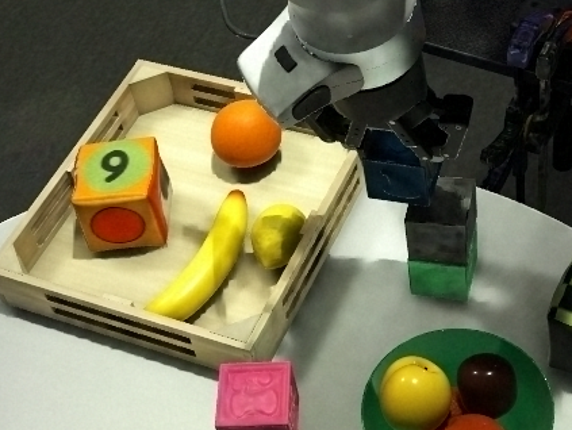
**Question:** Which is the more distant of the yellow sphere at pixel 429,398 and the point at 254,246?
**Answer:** the point at 254,246

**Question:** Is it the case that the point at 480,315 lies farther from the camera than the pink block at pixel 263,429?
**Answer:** yes

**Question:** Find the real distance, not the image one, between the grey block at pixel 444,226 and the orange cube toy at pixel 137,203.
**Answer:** 298 millimeters

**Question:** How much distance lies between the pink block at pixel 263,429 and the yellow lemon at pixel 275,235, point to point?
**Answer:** 279 millimeters

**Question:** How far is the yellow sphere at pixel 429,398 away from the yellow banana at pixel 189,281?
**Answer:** 282 millimeters

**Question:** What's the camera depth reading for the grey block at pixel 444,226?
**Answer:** 1064 millimeters

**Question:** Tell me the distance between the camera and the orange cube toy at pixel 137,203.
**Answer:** 1170 millimeters

